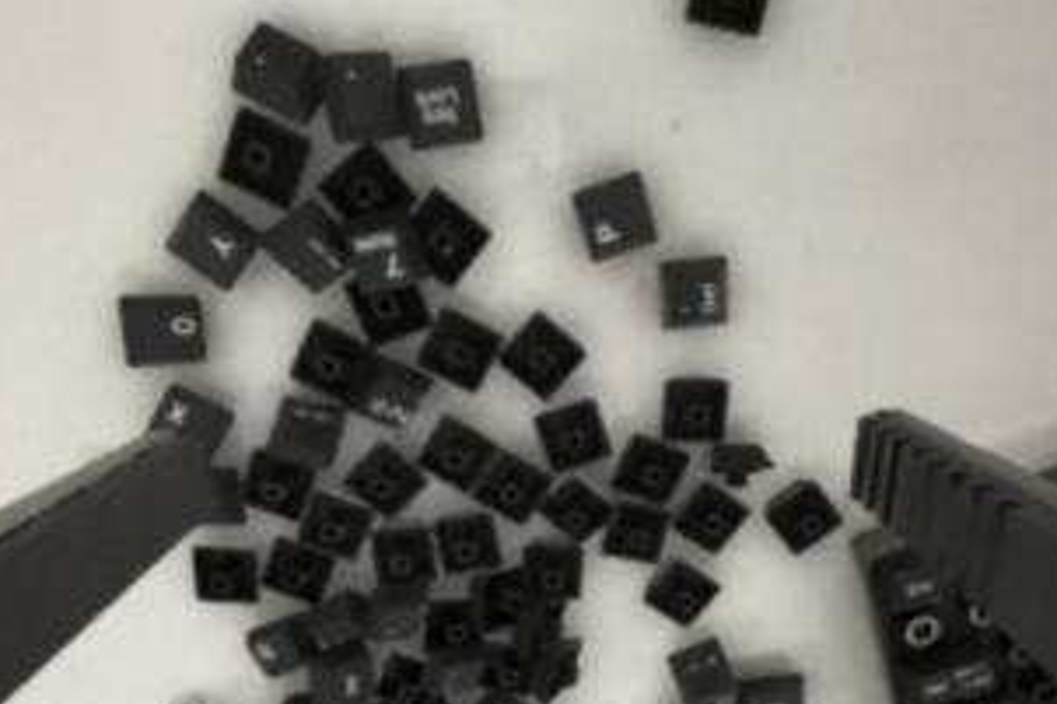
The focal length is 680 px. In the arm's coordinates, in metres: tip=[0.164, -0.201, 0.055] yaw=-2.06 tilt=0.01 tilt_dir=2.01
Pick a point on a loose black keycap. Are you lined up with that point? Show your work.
Loose black keycap: at (617, 232)
Going straight down, the gripper lands at: (537, 342)
Gap right in the picture ~ 0.021 m
Gap up in the picture ~ 0.029 m
Picture right, in the arm's axes = (cos(yaw), sin(yaw)) = (cos(-2.06), sin(-2.06)) = (-0.470, -0.883)
Picture up, in the arm's axes = (-sin(yaw), cos(yaw)) = (0.883, -0.470)
Move = gap right * picture right + gap up * picture up = 0.021 * (-0.470, -0.883) + 0.029 * (0.883, -0.470) = (0.016, -0.032) m
Goal = tip + move = (0.164, -0.201) + (0.016, -0.032) = (0.180, -0.233) m
Distance to move = sqrt(0.016**2 + (-0.032)**2) = 0.036 m
Lined up (within 0.02 m)? 0.036 >= 0.02, so no
